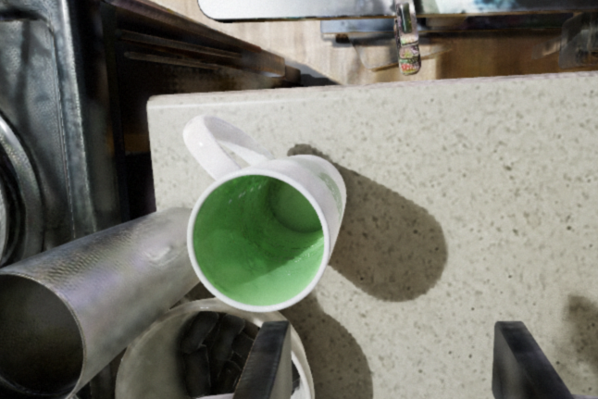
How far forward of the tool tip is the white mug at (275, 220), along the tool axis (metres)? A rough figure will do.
Approximately 0.28 metres
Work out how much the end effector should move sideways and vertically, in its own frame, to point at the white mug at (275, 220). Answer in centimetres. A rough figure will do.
Left: 8 centimetres; down: 6 centimetres
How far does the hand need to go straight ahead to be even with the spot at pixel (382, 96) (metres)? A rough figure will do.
Approximately 0.29 metres
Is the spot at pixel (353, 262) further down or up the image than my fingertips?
Up
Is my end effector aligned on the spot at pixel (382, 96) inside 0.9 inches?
No
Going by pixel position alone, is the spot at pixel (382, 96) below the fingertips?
No
